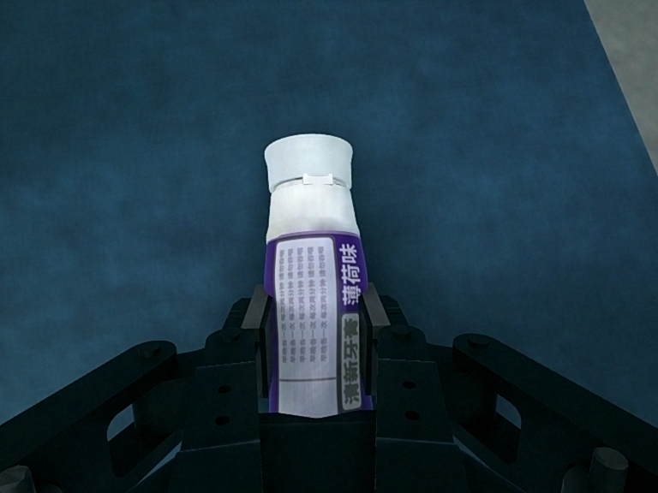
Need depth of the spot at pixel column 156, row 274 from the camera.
about 17.6 centimetres
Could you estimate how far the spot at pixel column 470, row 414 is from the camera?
about 10.7 centimetres
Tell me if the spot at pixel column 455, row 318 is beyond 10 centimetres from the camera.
yes
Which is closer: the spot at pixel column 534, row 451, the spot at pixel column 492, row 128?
the spot at pixel column 534, row 451
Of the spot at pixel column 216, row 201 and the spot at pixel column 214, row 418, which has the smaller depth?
the spot at pixel column 214, row 418
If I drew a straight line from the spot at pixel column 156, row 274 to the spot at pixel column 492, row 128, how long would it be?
about 15.9 centimetres
